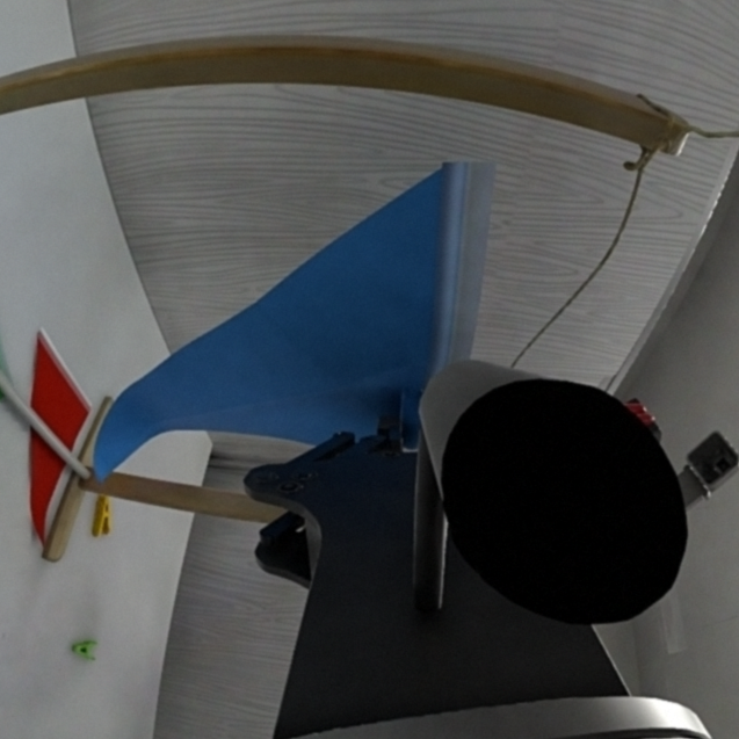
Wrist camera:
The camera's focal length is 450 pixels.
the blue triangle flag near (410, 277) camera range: 4.7 inches.
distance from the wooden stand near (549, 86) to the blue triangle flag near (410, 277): 3.0 inches.
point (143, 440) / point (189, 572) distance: 29.9 inches.
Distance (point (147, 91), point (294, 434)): 17.1 inches.
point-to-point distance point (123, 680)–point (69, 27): 33.2 inches.
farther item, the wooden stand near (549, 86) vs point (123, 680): Point (123, 680).
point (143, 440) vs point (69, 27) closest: Point (143, 440).
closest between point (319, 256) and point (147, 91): Point (319, 256).
